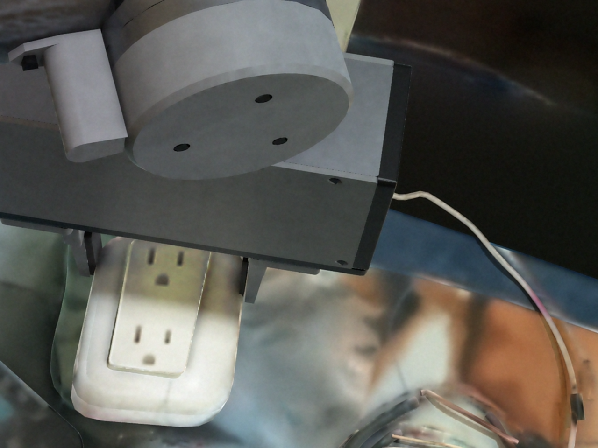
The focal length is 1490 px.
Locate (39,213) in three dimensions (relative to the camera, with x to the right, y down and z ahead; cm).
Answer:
(-9.2, -0.4, 52.9)

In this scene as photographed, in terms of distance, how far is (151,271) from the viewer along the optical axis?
0.614 metres

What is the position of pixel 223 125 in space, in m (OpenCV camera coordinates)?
(-0.016, -0.021, 0.319)

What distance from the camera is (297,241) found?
518 millimetres

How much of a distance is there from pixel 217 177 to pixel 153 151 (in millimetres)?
25

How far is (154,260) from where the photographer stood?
617 millimetres

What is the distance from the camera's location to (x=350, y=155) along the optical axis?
46.7 centimetres

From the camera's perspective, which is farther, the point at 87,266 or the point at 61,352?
the point at 61,352

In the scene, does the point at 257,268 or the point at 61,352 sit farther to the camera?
the point at 61,352

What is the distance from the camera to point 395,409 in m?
0.780

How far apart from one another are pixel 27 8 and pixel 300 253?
230 millimetres

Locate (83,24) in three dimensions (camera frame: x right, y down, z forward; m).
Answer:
(-0.046, -0.043, 0.319)

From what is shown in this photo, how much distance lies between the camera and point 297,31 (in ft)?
1.011

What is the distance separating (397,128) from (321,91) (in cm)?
15.8

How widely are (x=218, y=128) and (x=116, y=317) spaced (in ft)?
0.988

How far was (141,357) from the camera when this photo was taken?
0.598 metres

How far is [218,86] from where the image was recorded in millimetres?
301

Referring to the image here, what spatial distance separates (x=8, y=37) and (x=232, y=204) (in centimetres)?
18.8

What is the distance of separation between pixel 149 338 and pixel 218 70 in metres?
0.315

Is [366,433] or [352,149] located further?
[366,433]

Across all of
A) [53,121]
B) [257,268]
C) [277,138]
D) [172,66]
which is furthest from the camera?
[257,268]

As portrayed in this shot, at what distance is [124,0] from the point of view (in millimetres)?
318

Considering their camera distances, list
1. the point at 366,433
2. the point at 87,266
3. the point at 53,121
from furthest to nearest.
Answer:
the point at 366,433 → the point at 87,266 → the point at 53,121
